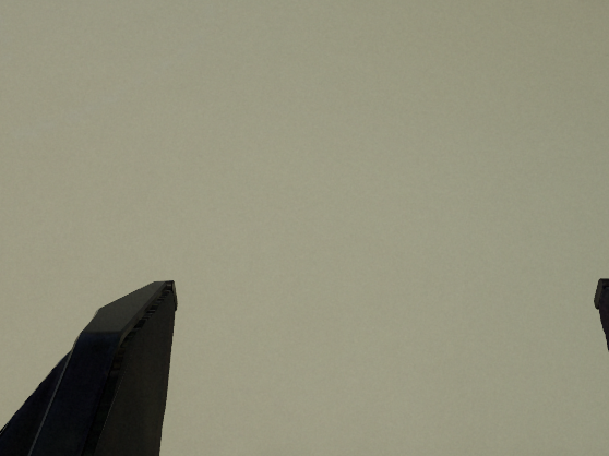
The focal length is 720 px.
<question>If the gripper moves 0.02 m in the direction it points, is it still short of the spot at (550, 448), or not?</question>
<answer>yes</answer>
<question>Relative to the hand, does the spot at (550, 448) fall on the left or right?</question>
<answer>From what I can see, right.</answer>
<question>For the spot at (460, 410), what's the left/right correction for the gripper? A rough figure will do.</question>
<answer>Probably 3 cm right.</answer>
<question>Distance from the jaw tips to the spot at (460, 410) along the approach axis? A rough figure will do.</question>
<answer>The spot at (460, 410) is 6 cm ahead.</answer>
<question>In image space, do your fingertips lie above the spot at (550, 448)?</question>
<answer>Yes.</answer>
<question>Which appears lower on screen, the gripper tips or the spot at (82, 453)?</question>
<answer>In the photo, the spot at (82, 453) appears lower than the gripper tips.</answer>
